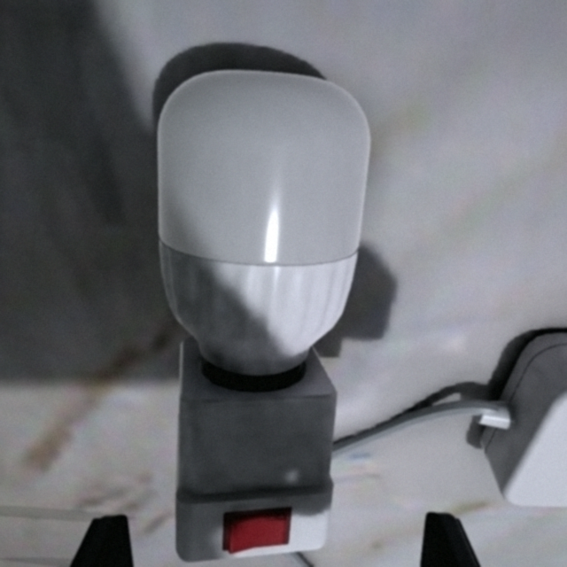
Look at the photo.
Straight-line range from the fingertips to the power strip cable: 10.5cm.
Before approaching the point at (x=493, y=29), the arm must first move 5.6cm right and 12.1cm up.
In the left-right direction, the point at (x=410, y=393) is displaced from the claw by 5.5cm right.
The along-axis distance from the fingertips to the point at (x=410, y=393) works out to 7.8cm.
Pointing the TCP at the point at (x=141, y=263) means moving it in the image up.
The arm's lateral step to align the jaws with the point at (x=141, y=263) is 4.7cm left.
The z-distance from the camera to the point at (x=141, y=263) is 16.6cm.
